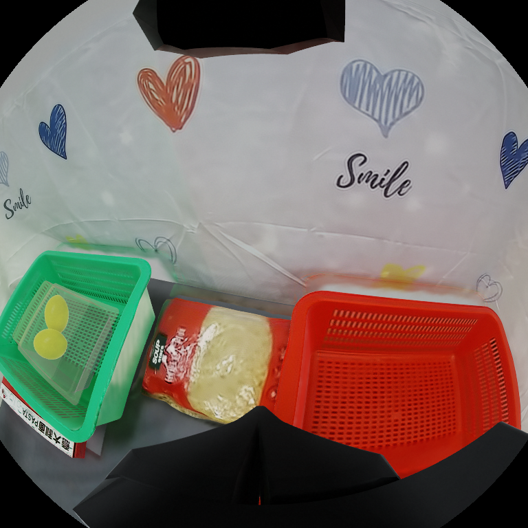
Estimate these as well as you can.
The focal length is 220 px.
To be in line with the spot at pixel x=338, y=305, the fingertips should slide 8.5 cm right.
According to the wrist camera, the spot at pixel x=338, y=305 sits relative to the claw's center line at 4.2 cm up.
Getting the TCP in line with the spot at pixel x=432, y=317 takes 21.9 cm right and 1.7 cm up.
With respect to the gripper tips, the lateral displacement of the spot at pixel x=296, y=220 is 3.9 cm right.
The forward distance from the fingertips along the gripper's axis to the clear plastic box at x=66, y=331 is 12.2 cm.
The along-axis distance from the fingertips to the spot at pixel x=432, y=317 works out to 13.2 cm.
